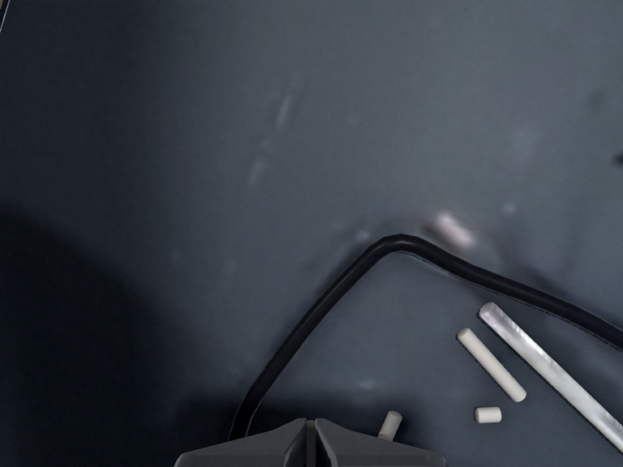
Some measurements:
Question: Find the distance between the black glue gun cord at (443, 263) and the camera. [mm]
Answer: 178

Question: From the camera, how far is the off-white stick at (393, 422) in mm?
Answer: 187

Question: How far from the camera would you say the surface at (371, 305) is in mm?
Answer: 185

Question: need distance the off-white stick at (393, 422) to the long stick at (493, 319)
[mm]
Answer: 43

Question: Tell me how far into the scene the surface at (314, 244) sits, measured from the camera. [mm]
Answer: 182

